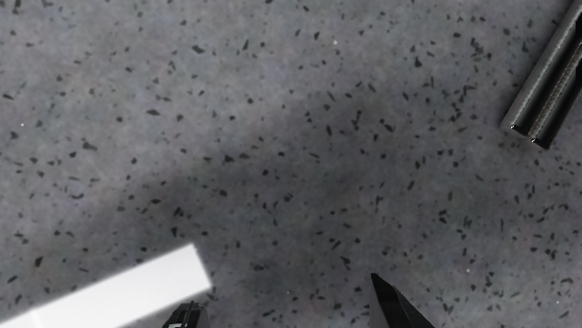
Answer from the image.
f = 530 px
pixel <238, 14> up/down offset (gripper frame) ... up by 7 centimeters
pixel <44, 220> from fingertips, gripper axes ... left by 6 centimeters; up by 1 centimeter; forward by 3 centimeters
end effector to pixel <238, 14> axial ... 5 centimeters
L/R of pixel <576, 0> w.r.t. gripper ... right
